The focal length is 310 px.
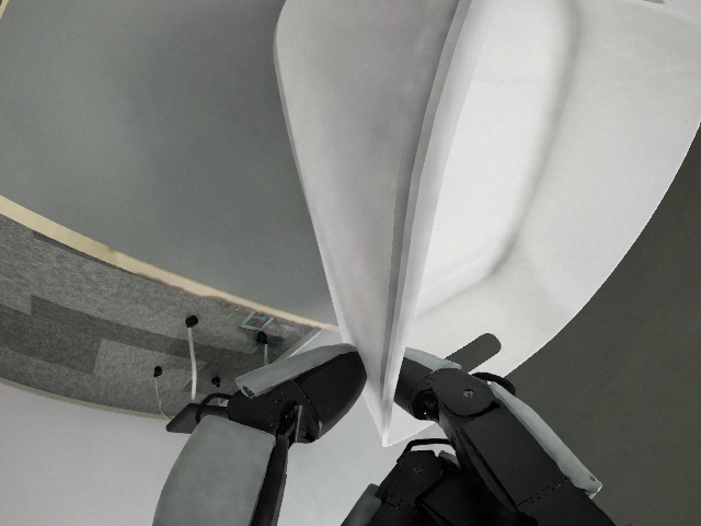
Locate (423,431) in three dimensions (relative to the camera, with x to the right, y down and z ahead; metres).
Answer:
(0.324, 0.748, 1.233)

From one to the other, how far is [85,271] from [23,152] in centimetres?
132.8

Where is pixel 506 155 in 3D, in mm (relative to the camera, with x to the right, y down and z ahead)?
(101, -70, 179)

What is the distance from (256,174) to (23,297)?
5.860 ft

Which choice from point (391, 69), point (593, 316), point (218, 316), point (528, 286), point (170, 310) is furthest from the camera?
point (218, 316)

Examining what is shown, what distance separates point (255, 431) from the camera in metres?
0.072

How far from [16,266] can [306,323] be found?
155.1 centimetres

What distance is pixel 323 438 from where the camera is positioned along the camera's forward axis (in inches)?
62.59

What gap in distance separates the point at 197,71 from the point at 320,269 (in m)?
0.208

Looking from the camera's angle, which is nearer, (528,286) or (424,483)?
(424,483)

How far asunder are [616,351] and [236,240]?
0.661m

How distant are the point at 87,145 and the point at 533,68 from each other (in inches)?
10.97

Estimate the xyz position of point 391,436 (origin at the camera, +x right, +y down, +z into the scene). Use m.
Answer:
(0.030, 0.126, 0.203)

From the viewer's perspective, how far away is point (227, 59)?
145 mm

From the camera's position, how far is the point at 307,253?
0.284m

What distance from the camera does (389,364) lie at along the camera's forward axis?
0.169 feet

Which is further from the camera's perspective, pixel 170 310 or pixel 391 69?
pixel 170 310

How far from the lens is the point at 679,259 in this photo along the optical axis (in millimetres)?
372

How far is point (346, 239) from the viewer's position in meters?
0.059

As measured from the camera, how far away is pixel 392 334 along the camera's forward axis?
0.043 meters

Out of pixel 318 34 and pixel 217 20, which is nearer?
pixel 318 34

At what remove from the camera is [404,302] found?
1.44 inches

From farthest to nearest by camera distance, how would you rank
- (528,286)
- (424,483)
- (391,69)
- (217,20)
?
(528,286)
(217,20)
(424,483)
(391,69)
